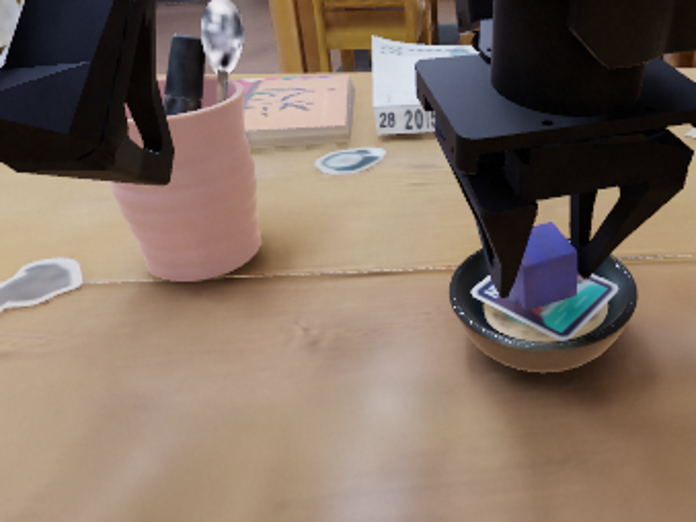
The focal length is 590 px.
> Is it the case that pixel (569, 107) lies farther from the camera than the grey sticker located at (19, 288)?
No
> Which is farther away in this picture, the long spoon located at (222, 33) or the dark glossy bowl located at (545, 350)?
The long spoon
> what is distance of pixel (582, 177) to the camera
Round it.
0.19 m
> How far back from the lens is the pink cup located at (206, 231)? Round it.
0.37 m
> Seen from the camera, which is farther off, pixel (504, 112) or pixel (167, 204)?
Pixel (167, 204)
> What depth does the camera see pixel (526, 257) at? Round it.
0.27 m
> Is pixel (497, 38) farther from the camera than pixel (405, 122), or is it the other way around?
Pixel (405, 122)
